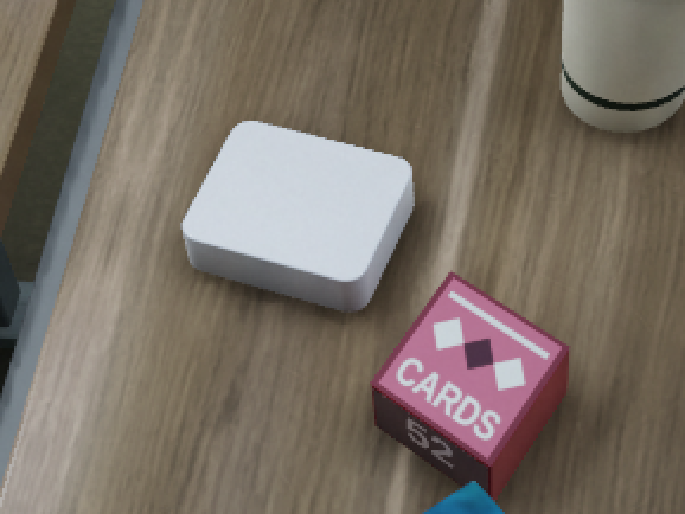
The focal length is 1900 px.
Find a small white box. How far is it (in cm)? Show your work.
Position in the image: (342, 233)
Opposite edges: (201, 186), (397, 242)
Size in pixels = sqrt((397 - 201)**2 + (242 - 186)**2) = 204 px
Actual size ~ 9.6 cm
Distance from the camera = focal length * actual size / size in pixels = 1900 * 9.6 / 204 = 89.4 cm
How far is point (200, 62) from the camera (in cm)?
97.7
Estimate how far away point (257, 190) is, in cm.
89.1
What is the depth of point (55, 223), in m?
0.936
